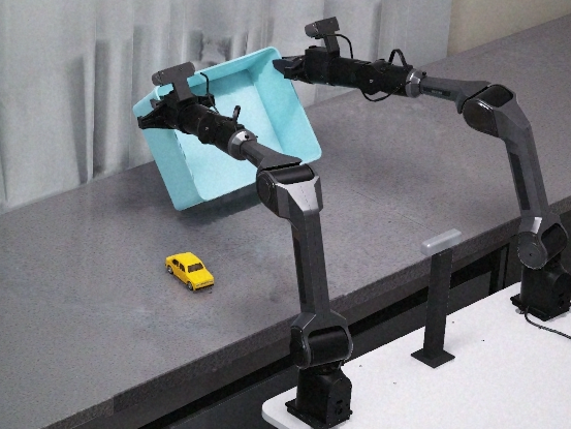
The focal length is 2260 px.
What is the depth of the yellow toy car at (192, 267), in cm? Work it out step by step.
Real span ~ 5.0 cm
Edge pixels: (182, 281), (199, 259)
Span in pixels = sqrt((199 - 182)**2 + (281 - 259)**2) = 28 px
Depth = focal length * real span / span in pixels = 2260 * 5.0 / 28 = 403.6 cm
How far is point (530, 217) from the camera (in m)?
4.253
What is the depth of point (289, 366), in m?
4.134
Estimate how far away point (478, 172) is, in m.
4.619
